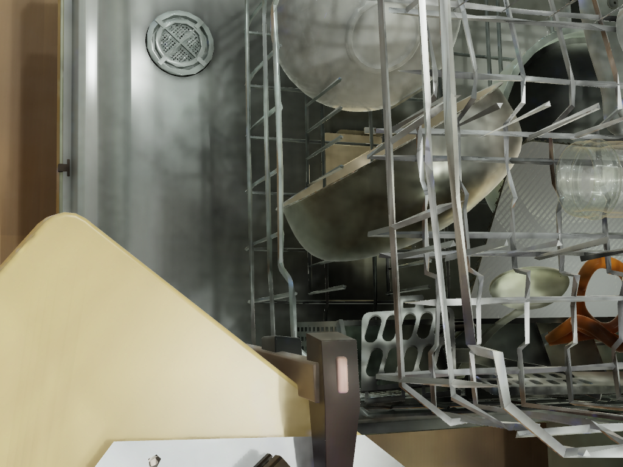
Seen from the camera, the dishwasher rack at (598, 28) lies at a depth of 68.2 centimetres.
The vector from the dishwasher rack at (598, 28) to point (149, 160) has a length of 49.8 centimetres.
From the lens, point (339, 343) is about 41.4 centimetres away.
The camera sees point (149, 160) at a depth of 96.4 centimetres.
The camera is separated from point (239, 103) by 100.8 centimetres.
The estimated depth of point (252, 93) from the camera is 101.5 centimetres.
